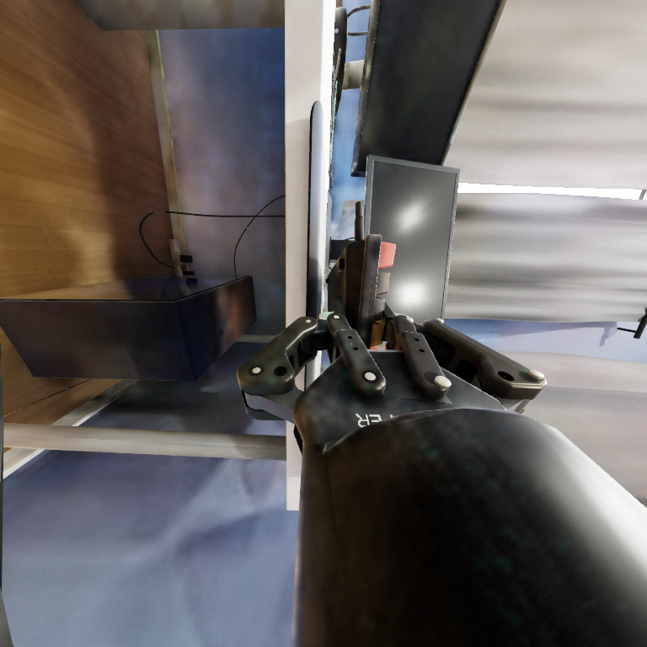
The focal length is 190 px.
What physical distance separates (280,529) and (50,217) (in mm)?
955

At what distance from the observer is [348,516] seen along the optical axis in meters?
0.034

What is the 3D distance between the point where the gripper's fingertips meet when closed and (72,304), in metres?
0.608

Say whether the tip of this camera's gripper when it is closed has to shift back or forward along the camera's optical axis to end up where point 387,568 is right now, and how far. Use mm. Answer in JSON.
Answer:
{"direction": "back", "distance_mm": 145}

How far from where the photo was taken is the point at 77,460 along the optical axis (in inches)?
18.85

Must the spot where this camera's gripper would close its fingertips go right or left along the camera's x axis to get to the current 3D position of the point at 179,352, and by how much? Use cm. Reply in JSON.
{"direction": "left", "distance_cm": 35.9}

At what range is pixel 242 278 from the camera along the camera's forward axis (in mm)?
731

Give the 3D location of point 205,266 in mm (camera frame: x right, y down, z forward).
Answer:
(-595, -286, 975)

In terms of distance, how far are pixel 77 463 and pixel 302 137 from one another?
2.725 ft

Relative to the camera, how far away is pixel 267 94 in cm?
79.9

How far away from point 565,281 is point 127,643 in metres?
1.646

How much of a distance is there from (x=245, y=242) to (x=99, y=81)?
23.51 inches

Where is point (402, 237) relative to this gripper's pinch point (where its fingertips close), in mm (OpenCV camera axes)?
(249, -289, 511)

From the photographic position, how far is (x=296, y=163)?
19.9 cm

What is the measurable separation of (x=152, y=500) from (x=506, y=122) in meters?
1.623

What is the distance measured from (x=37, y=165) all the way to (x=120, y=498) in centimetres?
83.3

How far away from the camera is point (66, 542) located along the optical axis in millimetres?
348

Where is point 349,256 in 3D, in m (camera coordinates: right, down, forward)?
(0.019, -0.048, 0.140)

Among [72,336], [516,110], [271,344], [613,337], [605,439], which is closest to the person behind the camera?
[271,344]

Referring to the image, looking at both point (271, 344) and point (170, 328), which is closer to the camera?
point (271, 344)

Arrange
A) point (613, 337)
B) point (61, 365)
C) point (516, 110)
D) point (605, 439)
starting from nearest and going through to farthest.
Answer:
point (61, 365) → point (605, 439) → point (516, 110) → point (613, 337)

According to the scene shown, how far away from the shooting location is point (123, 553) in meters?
0.339

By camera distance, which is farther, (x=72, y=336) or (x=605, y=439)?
(x=605, y=439)

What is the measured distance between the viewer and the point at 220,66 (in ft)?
2.557

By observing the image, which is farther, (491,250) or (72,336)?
(491,250)

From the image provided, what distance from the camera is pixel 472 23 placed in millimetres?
531

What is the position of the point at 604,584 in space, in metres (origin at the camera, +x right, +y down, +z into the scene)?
(0.030, 0.028, 0.021)
